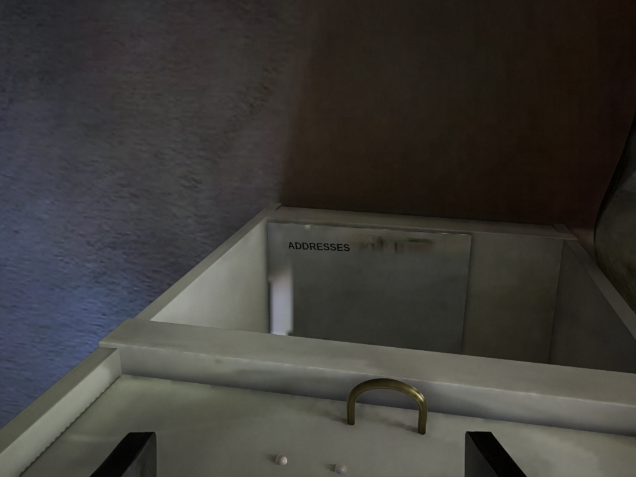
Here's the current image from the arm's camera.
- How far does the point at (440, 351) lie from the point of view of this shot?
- 82.3 cm
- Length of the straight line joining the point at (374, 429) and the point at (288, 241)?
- 46.0 cm
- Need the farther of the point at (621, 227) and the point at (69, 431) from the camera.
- The point at (621, 227)
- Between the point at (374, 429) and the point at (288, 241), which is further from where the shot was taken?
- The point at (288, 241)
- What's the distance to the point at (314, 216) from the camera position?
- 83.2 cm
